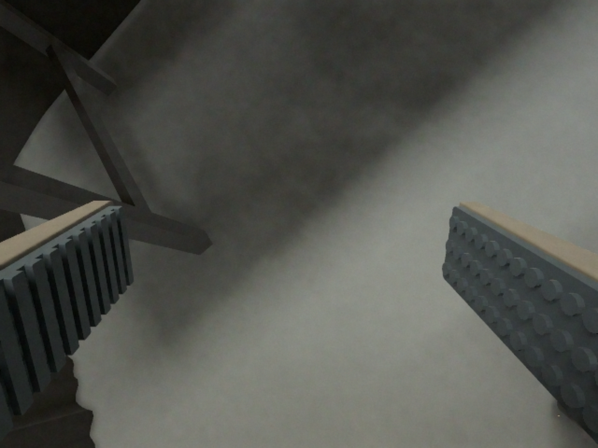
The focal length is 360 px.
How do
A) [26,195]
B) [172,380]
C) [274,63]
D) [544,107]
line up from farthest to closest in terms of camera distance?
[274,63]
[172,380]
[544,107]
[26,195]

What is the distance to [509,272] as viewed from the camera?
0.214 feet

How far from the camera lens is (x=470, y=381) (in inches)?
22.82

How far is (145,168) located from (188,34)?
0.39 metres

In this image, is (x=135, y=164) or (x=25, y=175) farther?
(x=135, y=164)

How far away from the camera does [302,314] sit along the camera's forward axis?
27.54 inches

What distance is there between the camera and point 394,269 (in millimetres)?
658

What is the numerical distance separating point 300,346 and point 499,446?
1.139ft

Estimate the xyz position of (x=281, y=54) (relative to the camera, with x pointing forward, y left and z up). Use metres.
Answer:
(0.854, 0.041, 0.400)

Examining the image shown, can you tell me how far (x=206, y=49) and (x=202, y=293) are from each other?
0.63 m

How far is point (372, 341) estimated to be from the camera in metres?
0.64

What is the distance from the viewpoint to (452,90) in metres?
0.69

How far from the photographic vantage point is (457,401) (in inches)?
22.82

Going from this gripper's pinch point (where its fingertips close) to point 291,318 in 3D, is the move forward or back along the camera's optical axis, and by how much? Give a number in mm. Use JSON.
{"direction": "forward", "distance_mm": 605}

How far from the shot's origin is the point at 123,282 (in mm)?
82

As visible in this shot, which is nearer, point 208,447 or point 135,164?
point 208,447

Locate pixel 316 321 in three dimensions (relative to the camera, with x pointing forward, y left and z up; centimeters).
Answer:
(68.7, -3.3, -18.5)

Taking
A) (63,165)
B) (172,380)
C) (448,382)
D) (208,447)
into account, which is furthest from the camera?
(63,165)

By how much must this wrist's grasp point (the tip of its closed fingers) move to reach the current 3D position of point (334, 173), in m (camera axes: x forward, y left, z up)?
(0.640, -0.076, 0.105)

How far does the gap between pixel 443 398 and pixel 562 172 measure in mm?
419

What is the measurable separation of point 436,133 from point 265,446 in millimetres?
667

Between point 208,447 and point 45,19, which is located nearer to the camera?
point 208,447

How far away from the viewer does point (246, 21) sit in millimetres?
915

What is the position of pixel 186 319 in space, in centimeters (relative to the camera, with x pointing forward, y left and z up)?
(78.7, 24.4, -20.8)

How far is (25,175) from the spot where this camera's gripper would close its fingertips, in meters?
0.50

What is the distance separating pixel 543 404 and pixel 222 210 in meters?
0.67

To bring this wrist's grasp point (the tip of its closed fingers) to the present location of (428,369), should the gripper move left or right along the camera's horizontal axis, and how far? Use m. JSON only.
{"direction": "right", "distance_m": 0.218}
